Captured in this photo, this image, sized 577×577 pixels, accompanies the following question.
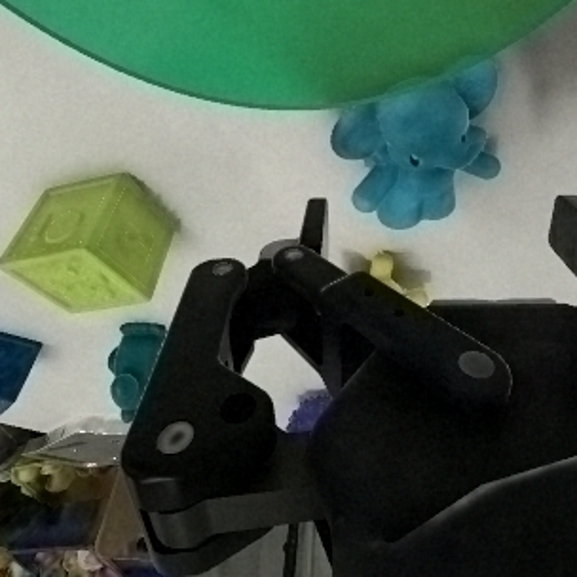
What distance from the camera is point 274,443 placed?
82 millimetres

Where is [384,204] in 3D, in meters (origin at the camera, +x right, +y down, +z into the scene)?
(0.054, -0.048, 0.218)

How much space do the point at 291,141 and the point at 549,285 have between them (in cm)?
23.7

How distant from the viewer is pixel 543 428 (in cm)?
7.1

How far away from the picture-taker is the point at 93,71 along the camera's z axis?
7.43 inches

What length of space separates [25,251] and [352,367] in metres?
0.201

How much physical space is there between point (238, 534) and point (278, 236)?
215mm

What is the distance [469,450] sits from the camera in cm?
7.0

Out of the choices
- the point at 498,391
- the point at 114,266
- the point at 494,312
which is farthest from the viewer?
the point at 114,266

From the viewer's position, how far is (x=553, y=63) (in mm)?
155

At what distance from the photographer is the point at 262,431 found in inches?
3.04

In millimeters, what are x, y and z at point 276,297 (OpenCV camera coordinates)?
(-2, 0, 116)

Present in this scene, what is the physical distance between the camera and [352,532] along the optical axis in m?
0.065

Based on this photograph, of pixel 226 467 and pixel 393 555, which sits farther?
pixel 226 467

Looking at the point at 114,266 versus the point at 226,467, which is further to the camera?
the point at 114,266

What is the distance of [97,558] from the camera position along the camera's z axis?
124.3cm
